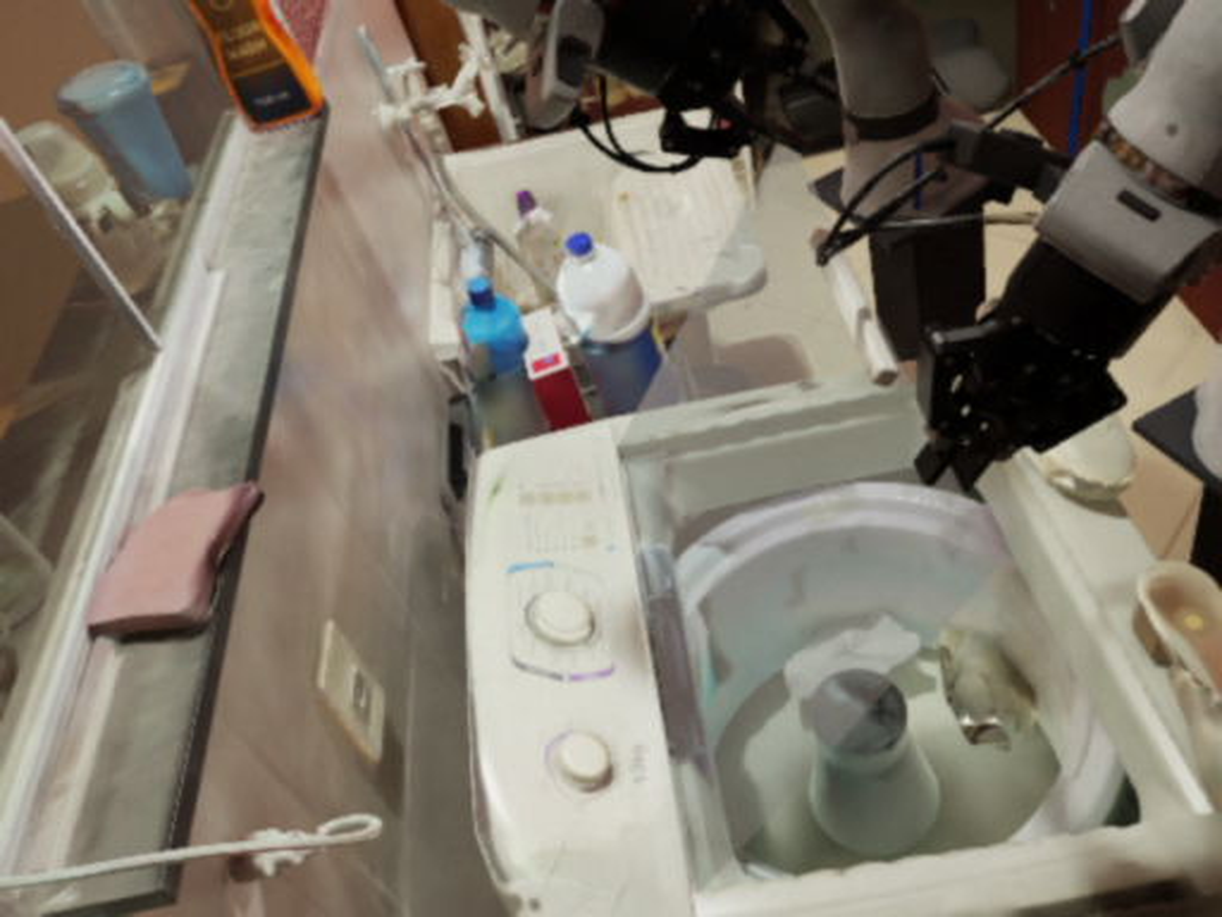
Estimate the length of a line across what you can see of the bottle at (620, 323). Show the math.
Real size ≈ 10.2 cm
Endpoints: (575, 346), (651, 308)
Apparent size = √((651 - 575)² + (346 - 308)²) = 85 px
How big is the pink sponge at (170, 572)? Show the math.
Real size ≈ 11.8 cm
Endpoints: (123, 634), (238, 485)
Apparent size = √((238 - 123)² + (634 - 485)²) = 188 px
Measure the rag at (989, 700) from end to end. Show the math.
Real size ≈ 14.8 cm
Endpoints: (933, 644), (1026, 737)
Apparent size = √((1026 - 933)² + (737 - 644)²) = 132 px
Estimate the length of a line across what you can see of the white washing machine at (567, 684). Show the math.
Real size ≈ 17.1 cm
Endpoints: (467, 701), (653, 670)
Apparent size = √((653 - 467)² + (701 - 670)²) = 189 px
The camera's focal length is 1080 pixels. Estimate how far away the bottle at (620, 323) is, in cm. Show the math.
Depth = focal length · real size / apparent size = 1080 · 10.2 / 85 = 129.6 cm
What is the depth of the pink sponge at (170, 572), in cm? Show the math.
Depth = focal length · real size / apparent size = 1080 · 11.8 / 188 = 67.8 cm
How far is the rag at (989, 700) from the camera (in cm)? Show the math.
Depth = focal length · real size / apparent size = 1080 · 14.8 / 132 = 121.1 cm
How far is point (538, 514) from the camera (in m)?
1.09
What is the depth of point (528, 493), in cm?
110.8
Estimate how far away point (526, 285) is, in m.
2.08
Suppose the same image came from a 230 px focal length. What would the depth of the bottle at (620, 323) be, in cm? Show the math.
Depth = focal length · real size / apparent size = 230 · 10.2 / 85 = 27.6 cm
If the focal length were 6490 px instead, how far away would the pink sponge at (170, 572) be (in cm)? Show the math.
Depth = focal length · real size / apparent size = 6490 · 11.8 / 188 = 407.4 cm
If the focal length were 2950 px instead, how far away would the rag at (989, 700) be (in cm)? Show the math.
Depth = focal length · real size / apparent size = 2950 · 14.8 / 132 = 330.8 cm
